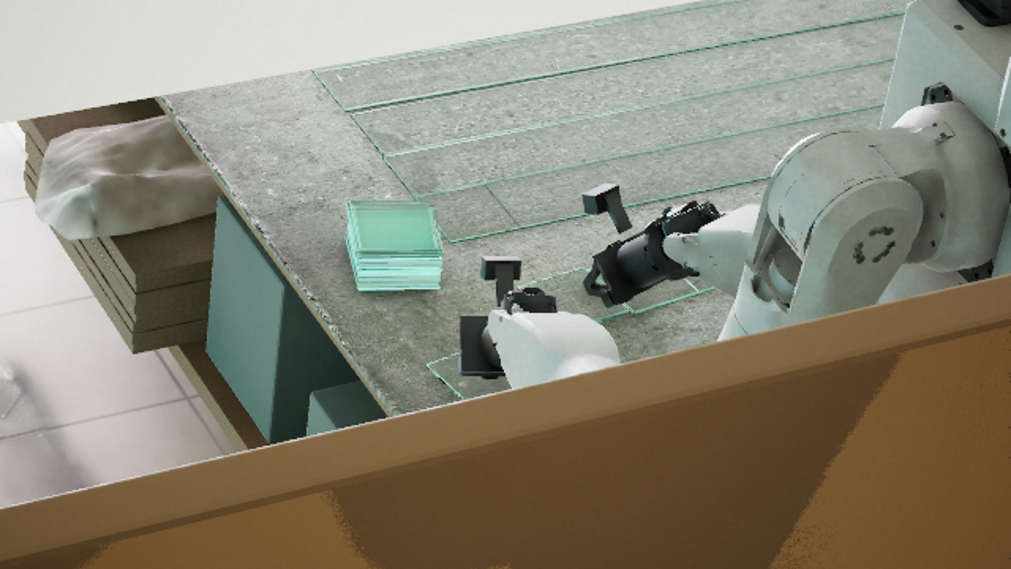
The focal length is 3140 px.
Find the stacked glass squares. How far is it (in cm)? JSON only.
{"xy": [375, 229], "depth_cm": 378.9}
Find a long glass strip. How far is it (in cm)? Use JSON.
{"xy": [571, 54], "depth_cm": 427.7}
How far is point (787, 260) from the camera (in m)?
2.90
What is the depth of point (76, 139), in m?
4.54
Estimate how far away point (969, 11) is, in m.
2.91
